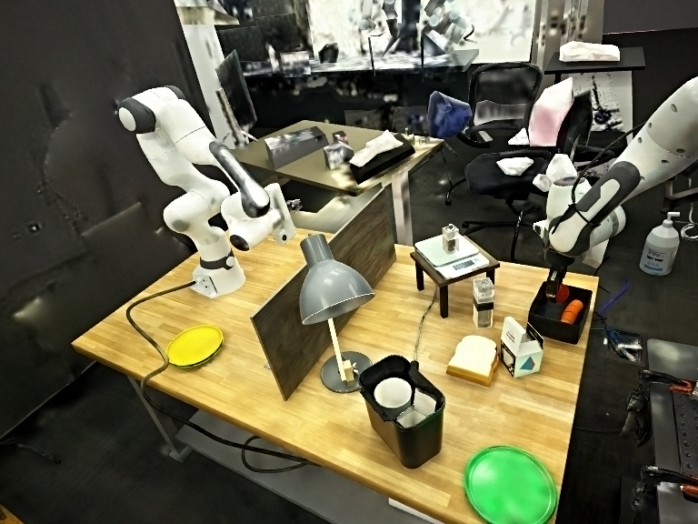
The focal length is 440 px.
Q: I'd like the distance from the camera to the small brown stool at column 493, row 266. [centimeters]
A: 131.8
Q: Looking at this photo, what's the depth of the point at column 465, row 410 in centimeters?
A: 108.6
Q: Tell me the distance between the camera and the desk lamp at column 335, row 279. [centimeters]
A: 82.4
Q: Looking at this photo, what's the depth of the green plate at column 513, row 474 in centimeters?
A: 92.9
